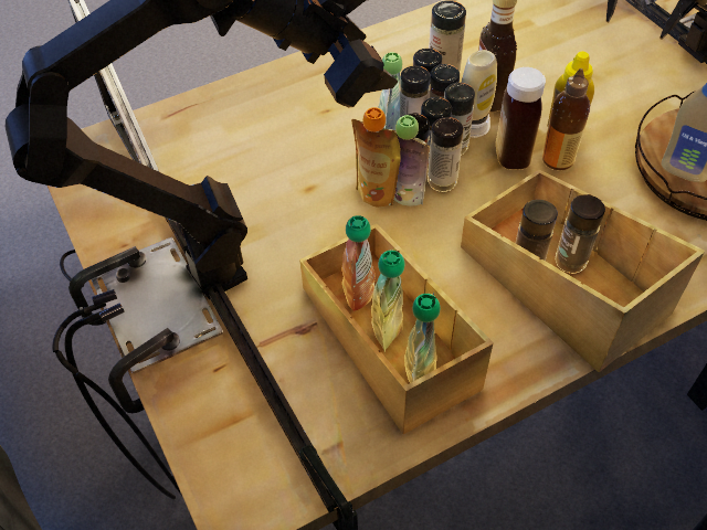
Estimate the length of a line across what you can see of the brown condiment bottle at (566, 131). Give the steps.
Actual span: about 5.1 cm
Endpoints: (548, 127), (582, 135)
Apparent span = sqrt((582 - 548)^2 + (135 - 127)^2) = 35 px
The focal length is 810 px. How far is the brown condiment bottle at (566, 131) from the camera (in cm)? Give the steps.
Distance from the camera = focal length * actual span / apparent span = 810 * 5.1 / 35 = 118.0 cm
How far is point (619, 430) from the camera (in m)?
1.854
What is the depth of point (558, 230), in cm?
117.2
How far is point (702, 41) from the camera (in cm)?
135.1
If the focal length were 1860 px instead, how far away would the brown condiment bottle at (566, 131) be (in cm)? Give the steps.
Distance from the camera = focal length * actual span / apparent span = 1860 * 5.1 / 35 = 271.0 cm
